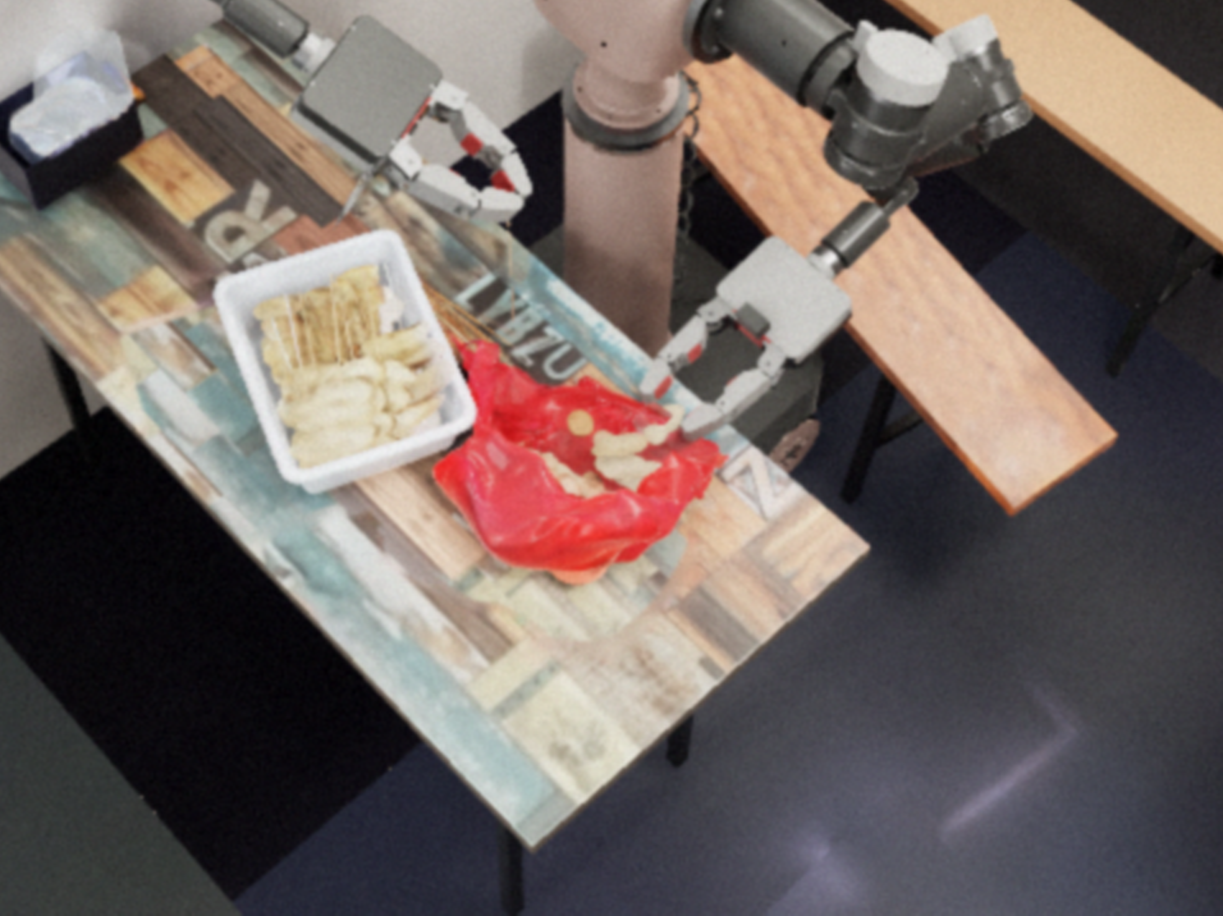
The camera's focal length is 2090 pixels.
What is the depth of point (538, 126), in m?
3.768
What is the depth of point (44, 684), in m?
3.115
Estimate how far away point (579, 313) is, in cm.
270.9
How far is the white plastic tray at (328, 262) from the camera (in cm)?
253.5
